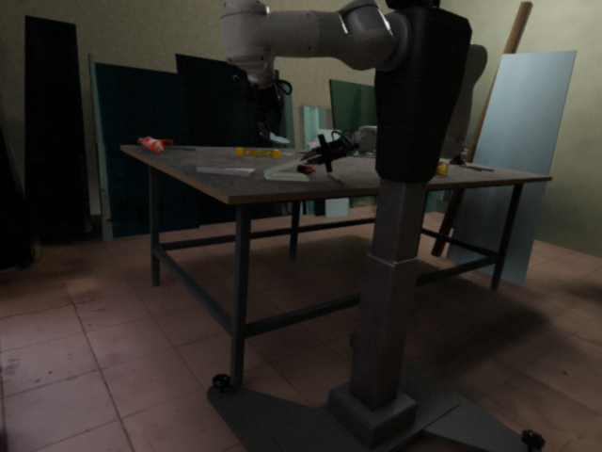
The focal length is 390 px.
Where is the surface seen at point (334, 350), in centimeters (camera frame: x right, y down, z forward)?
(15.1, 56.4, 178.7)

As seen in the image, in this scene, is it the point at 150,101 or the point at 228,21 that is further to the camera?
the point at 150,101

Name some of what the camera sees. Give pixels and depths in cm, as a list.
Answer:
- orange caulk gun [156, 146]: 186.2 cm
- white speed square [216, 170]: 145.8 cm
- yellow spirit level [252, 153]: 207.3 cm

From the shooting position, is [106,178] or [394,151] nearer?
[394,151]

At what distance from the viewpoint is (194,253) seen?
109.60 inches

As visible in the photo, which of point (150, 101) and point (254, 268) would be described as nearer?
point (254, 268)

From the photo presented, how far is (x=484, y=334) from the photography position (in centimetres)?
204.3

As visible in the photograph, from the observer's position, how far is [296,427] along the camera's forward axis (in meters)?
1.255

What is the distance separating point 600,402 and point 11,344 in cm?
241.9

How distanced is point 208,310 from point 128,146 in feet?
3.295

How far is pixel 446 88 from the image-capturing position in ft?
3.252

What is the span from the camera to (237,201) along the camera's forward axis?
3.750 feet

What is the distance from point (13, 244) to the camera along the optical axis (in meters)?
2.226

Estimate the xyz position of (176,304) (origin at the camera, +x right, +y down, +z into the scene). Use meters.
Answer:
(-0.653, 0.411, 2.067)

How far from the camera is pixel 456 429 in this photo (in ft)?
4.269

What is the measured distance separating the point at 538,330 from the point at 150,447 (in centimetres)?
198.7

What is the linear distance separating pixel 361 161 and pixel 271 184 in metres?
1.074

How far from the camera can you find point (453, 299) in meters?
2.418
